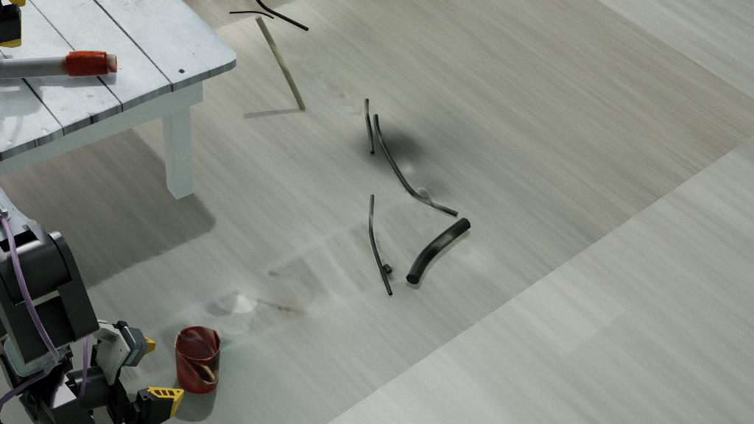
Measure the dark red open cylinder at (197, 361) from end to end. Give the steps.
Actual span ≈ 10.4 cm
Endpoints: (197, 326), (197, 393)
Span in the image = 393 - 326 = 67 px
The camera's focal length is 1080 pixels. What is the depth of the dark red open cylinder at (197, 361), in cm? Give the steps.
Distance = focal length × actual span / span in the image = 1080 × 10.4 / 67 = 167.6 cm
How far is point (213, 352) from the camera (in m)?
1.631
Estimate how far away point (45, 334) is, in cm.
116.0
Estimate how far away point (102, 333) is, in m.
1.455
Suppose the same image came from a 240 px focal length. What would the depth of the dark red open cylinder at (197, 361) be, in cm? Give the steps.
Distance = focal length × actual span / span in the image = 240 × 10.4 / 67 = 37.3 cm
